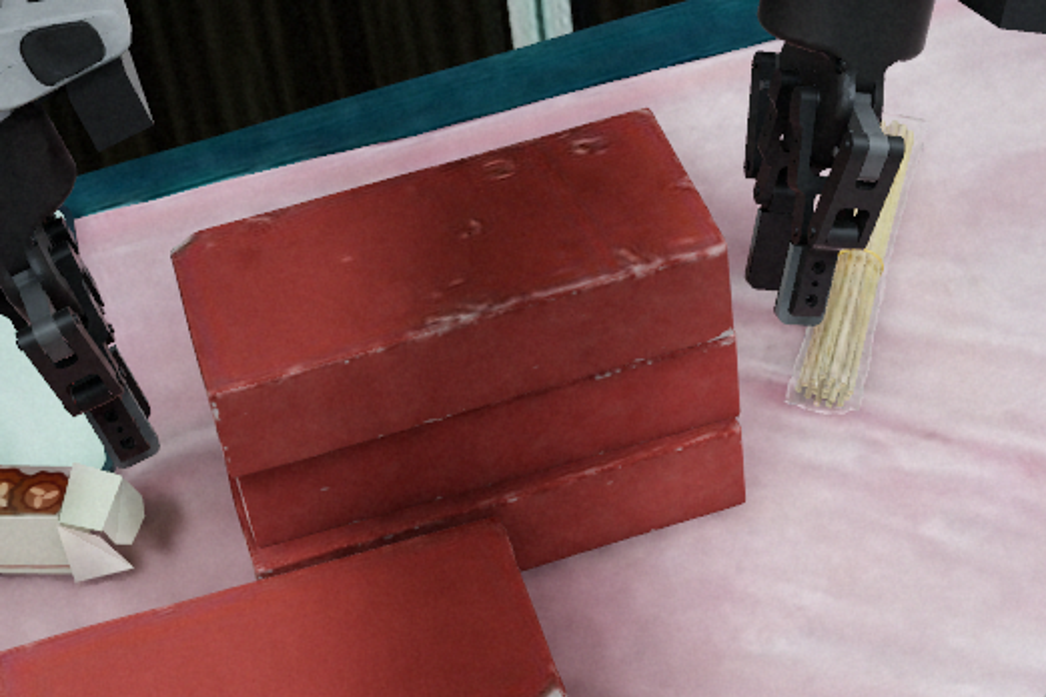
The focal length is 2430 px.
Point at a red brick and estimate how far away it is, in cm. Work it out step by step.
Pixel: (383, 481)
Opposite edges: (247, 518), (737, 372)
Span in pixels = √((737 - 247)² + (518 - 372)²) = 511 px
Physical span ≈ 23.7 cm
Depth = focal length · physical span / span in pixels = 2430 · 23.7 / 511 = 112.7 cm
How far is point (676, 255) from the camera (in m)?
1.087
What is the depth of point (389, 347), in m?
1.060
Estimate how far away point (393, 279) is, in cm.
108.9
